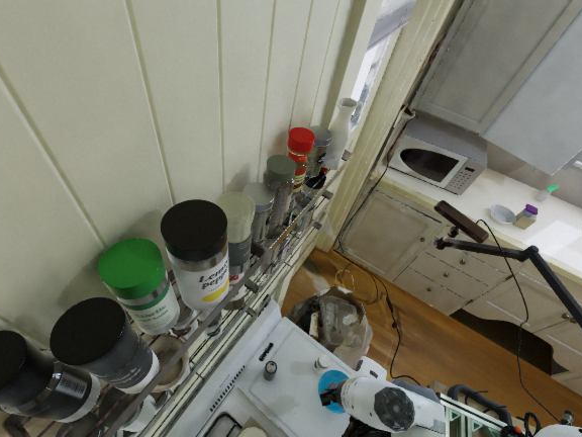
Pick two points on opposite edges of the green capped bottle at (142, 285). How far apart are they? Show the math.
Real size ≈ 5.2 cm
Endpoints: (121, 303), (165, 268)
Apparent size = √((165 - 121)² + (303 - 268)²) = 56 px
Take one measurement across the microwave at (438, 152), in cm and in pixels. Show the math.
Real size ≈ 48.9 cm
Endpoints: (400, 137), (482, 171)
Apparent size = √((482 - 400)² + (171 - 137)²) = 89 px
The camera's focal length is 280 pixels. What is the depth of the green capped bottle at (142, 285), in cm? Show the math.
Depth = focal length × real size / apparent size = 280 × 5.2 / 56 = 26.0 cm
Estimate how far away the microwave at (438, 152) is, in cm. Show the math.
Depth = focal length × real size / apparent size = 280 × 48.9 / 89 = 153.8 cm
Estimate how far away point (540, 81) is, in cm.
132.7
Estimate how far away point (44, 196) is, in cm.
19.4
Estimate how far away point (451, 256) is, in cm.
184.7
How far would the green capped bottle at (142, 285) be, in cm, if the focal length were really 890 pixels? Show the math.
Depth = focal length × real size / apparent size = 890 × 5.2 / 56 = 82.6 cm
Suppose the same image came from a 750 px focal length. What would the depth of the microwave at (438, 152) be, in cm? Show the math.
Depth = focal length × real size / apparent size = 750 × 48.9 / 89 = 412.1 cm
